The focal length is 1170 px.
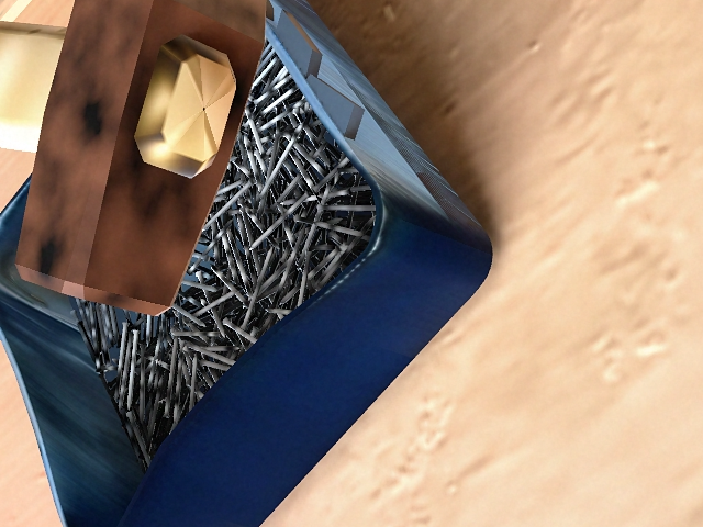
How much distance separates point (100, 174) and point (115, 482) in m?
0.120

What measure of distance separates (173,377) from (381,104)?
82 mm

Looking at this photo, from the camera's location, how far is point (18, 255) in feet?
0.598

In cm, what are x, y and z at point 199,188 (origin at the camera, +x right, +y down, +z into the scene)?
(-2.4, -1.2, 18.2)

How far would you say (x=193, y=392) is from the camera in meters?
0.272

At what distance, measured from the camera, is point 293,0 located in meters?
0.278

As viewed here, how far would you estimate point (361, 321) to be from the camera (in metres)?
0.223

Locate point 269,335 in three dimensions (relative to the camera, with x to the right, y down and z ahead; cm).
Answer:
(-1.5, 1.4, 22.1)

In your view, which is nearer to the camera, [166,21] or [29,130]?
[166,21]

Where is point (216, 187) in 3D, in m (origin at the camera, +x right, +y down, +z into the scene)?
(-0.021, -0.012, 0.184)

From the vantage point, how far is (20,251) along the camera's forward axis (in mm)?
182

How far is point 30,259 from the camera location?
0.179 meters

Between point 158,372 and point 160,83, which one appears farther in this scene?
point 158,372

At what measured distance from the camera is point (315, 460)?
0.247 meters

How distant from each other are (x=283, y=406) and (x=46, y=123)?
0.079m

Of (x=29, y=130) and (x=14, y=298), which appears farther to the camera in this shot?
(x=14, y=298)

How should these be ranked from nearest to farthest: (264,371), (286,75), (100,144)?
1. (100,144)
2. (264,371)
3. (286,75)

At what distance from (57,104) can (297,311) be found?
0.200 feet

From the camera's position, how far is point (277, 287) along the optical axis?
0.850 feet

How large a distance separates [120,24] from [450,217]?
0.257 feet

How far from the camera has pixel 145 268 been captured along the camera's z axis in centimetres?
17.8

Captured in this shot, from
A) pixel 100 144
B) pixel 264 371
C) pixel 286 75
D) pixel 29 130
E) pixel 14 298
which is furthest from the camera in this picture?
pixel 14 298
